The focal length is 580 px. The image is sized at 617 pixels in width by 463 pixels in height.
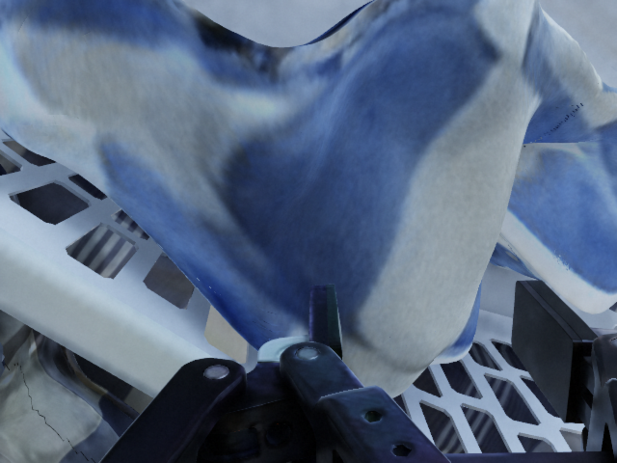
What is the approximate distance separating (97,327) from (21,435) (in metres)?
0.159

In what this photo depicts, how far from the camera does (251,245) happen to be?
23.0 cm

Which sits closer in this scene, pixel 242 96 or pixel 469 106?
pixel 242 96

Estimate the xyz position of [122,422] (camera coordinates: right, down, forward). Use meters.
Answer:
(-0.117, 0.120, 0.369)

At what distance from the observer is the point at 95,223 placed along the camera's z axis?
0.287 m

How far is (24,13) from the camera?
231 millimetres

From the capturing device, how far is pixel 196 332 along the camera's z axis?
0.250 meters

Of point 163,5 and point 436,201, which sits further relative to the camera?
point 436,201

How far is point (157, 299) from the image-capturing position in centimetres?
25.4

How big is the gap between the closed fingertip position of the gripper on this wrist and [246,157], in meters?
0.091

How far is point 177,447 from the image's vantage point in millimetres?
93

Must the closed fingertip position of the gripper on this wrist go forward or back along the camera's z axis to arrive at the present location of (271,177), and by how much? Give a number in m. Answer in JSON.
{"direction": "forward", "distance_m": 0.049}

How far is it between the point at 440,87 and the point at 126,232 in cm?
17.3

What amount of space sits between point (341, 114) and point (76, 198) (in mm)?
273

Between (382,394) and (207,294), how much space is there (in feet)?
0.517

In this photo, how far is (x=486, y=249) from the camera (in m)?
0.253

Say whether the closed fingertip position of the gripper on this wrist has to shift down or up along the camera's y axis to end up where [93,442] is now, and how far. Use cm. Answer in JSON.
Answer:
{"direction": "down", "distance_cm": 10.3}

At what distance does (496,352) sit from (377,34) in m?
0.312

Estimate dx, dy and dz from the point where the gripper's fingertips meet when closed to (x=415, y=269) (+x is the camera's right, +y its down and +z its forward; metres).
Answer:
(0.011, -0.008, 0.071)

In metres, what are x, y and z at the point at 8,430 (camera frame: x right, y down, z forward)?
(-0.166, 0.110, 0.323)

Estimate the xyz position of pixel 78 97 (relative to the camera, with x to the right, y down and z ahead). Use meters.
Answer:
(-0.094, -0.054, 0.238)

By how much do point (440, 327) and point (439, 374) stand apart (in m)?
0.142

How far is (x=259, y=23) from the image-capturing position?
470 millimetres

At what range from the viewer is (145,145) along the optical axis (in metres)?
0.237

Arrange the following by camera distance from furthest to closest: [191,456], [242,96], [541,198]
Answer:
[541,198]
[242,96]
[191,456]

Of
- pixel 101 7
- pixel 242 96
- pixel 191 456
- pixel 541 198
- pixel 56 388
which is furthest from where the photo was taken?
pixel 541 198

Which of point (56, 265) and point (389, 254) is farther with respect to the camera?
point (389, 254)
